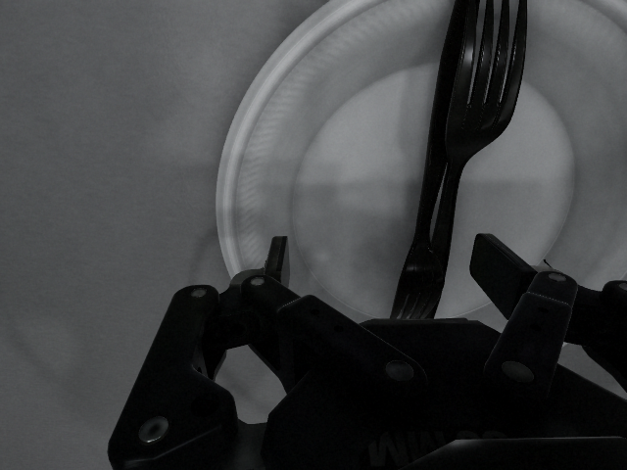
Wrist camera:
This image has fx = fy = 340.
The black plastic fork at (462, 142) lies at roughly 14.6 centimeters from the camera.
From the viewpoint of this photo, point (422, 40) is 14.6 centimeters away.
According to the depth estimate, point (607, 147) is 16.3 centimeters from the camera.
